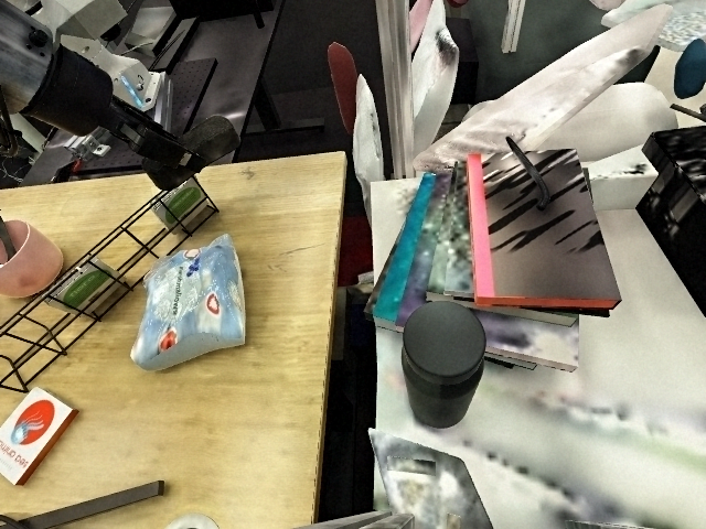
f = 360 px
Input: quick q: the black bottle at pixel (444, 373) farther from cam than the black block at pixel (203, 140)? Reply YES or NO.
Output: NO
Input: How far away from the viewer does point (660, 332) sit (metres)? Just the number.
Output: 0.487
Input: How much farther off is point (146, 24) than the stacked book at pixel (509, 229) (metres)? Just the number.
Output: 0.856
Input: what is the distance from camera to point (460, 24) minus the distance to the black holder at pixel (88, 260)
Use metres. Just the number.
Output: 0.400
